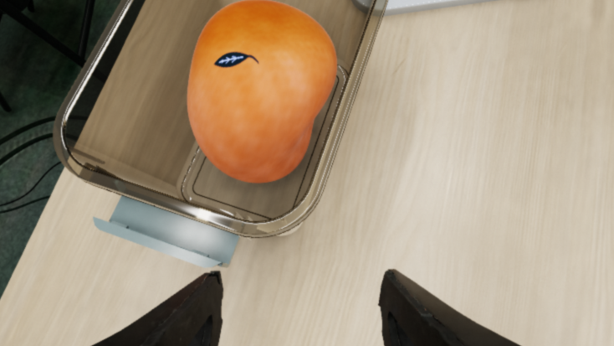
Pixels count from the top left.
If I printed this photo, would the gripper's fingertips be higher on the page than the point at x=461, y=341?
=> Yes.
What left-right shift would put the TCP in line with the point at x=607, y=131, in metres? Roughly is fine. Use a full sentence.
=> The lateral shift required before the jaws line up with the point at x=607, y=131 is 0.30 m right.
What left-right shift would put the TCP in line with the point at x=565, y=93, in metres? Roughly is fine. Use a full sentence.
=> The lateral shift required before the jaws line up with the point at x=565, y=93 is 0.27 m right.
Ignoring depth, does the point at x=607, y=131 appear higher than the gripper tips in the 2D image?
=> Yes.
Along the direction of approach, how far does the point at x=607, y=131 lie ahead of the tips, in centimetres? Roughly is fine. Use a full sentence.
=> Along the tool axis, the point at x=607, y=131 sits beyond the tool tip by 22 cm.
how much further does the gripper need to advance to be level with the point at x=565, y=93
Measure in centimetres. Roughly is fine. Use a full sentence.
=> To be level with the point at x=565, y=93, the gripper must still advance 25 cm.
